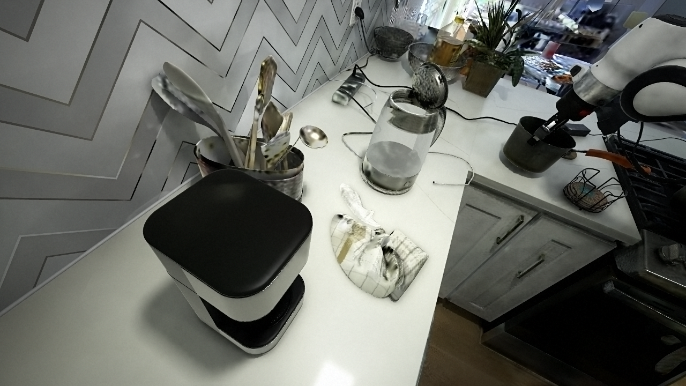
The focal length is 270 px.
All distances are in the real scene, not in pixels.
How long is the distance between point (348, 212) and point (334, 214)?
0.126 feet

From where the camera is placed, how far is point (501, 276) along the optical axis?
1.126 meters

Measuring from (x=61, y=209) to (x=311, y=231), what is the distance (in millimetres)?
445

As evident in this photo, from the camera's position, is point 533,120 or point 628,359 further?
point 628,359

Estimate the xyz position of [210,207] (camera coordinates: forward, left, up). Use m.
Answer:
(0.331, 0.161, -0.017)

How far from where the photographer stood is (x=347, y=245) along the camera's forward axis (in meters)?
0.594

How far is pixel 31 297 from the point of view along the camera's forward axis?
18.09 inches

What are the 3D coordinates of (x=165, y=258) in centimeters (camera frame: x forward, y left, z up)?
(29.7, 19.3, -7.2)

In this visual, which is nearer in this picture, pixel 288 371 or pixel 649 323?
pixel 288 371

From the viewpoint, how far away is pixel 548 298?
105.1 centimetres

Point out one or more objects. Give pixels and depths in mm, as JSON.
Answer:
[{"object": "dark pot", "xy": [562, 141], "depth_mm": 870}, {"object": "coffee machine", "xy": [231, 217], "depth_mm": 325}, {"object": "potted green plant", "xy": [481, 64], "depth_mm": 1183}, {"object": "checked white dish towel", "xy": [386, 275], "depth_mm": 560}, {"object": "cabinet door", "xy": [569, 246], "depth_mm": 905}, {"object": "glass electric kettle", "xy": [394, 130], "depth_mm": 619}]

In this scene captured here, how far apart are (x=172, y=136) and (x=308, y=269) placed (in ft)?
1.335

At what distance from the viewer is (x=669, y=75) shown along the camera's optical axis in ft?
1.563

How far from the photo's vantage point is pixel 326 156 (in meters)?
0.818

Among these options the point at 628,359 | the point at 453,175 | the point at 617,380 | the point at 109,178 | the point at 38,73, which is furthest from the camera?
the point at 617,380

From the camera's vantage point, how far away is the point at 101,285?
488 millimetres

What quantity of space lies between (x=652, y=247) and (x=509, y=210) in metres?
0.355

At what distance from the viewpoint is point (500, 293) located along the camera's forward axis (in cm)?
120.0
